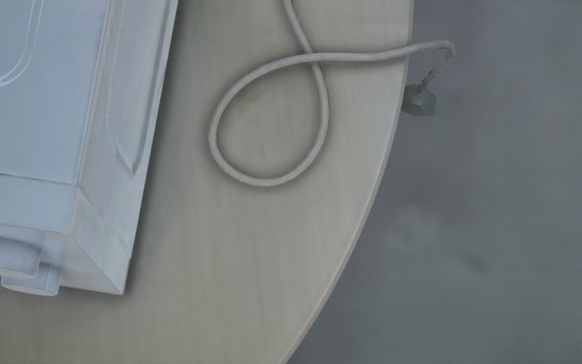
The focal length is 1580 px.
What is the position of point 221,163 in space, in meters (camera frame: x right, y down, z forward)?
(-0.051, -0.013, 1.146)

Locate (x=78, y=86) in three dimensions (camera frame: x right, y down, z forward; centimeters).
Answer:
(-12.2, -5.5, 90.4)

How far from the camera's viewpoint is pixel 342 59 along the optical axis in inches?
45.56

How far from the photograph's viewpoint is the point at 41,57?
0.908 meters

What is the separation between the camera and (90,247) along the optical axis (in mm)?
962

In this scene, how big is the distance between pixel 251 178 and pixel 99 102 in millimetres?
239

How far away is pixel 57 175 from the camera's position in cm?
89.4

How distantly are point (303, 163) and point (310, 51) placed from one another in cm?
8.5

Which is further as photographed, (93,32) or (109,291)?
(109,291)

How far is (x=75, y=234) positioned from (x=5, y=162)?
0.190ft

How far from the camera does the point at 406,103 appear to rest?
1.376 meters

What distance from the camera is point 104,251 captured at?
39.88 inches

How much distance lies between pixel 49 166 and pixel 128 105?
0.150 m

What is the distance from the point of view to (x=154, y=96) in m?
1.121

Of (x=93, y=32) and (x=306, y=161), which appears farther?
(x=306, y=161)

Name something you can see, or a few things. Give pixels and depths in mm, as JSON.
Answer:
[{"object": "microwave power cord", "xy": [308, 160], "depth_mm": 1145}]

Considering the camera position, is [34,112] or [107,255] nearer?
[34,112]

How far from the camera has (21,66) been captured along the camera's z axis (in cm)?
90.8
